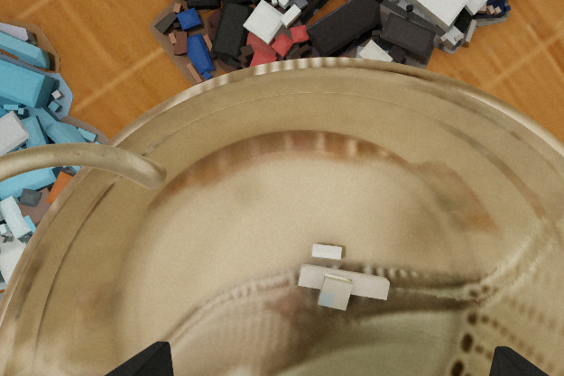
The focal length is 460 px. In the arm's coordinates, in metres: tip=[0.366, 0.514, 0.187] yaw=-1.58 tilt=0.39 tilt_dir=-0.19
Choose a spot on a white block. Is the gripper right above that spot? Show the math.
White block: at (332, 255)
Going straight down, the gripper lands at: (314, 257)
Error right in the picture: about 0.009 m
Error up in the picture: about 0.003 m
Picture right, in the arm's axes = (cos(yaw), sin(yaw)) = (cos(-1.58), sin(-1.58)) = (-0.009, -1.000)
Picture up, in the arm's axes = (-sin(yaw), cos(yaw)) = (1.000, -0.009)
Move = error right * picture right + error up * picture up = 0.009 * (-0.009, -1.000) + 0.003 * (1.000, -0.009) = (0.003, -0.009) m
Goal = tip + move = (0.366, 0.514) + (0.003, -0.009) = (0.369, 0.505) m
Length of the move = sqrt(0.003^2 + (-0.009)^2) = 0.009 m
Lined up (within 0.02 m)? 0.009 < 0.02, so yes
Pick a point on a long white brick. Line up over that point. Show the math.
Long white brick: at (381, 284)
Going straight down, the gripper lands at: (314, 257)
Error right in the picture: about 0.037 m
Error up in the picture: about -0.014 m
Picture right, in the arm's axes = (cos(yaw), sin(yaw)) = (cos(-1.58), sin(-1.58)) = (-0.009, -1.000)
Picture up, in the arm's axes = (-sin(yaw), cos(yaw)) = (1.000, -0.009)
Move = error right * picture right + error up * picture up = 0.037 * (-0.009, -1.000) + (-0.014) * (1.000, -0.009) = (-0.014, -0.037) m
Goal = tip + move = (0.366, 0.514) + (-0.014, -0.037) = (0.352, 0.477) m
Length of the move = sqrt((-0.014)^2 + (-0.037)^2) = 0.040 m
Already lined up (within 0.02 m)? 0.040 >= 0.02, so no
